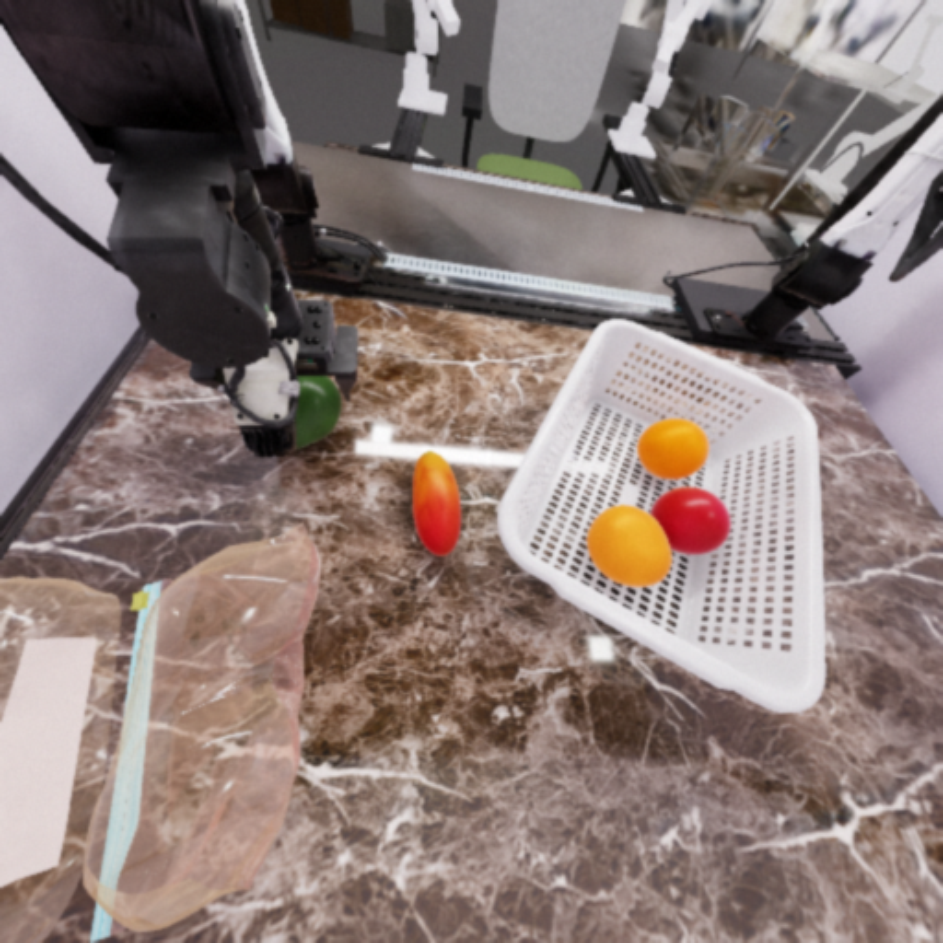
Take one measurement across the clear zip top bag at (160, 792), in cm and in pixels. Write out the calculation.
Physical size ≈ 23.1 cm
Endpoints: (160, 582), (160, 930)
Apparent size = 930 - 582 = 348 px
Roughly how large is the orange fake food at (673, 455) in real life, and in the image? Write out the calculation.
Physical size ≈ 7.0 cm
Endpoints: (673, 418), (673, 478)
Apparent size = 478 - 418 = 60 px
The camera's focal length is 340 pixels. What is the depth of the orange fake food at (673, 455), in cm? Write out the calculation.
Distance from the camera = focal length × physical size / apparent size = 340 × 7.0 / 60 = 39.7 cm
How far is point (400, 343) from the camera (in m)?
0.496
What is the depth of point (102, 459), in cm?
35.3
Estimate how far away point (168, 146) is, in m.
0.175
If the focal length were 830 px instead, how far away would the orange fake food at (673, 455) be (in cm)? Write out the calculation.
Distance from the camera = focal length × physical size / apparent size = 830 × 7.0 / 60 = 96.8 cm
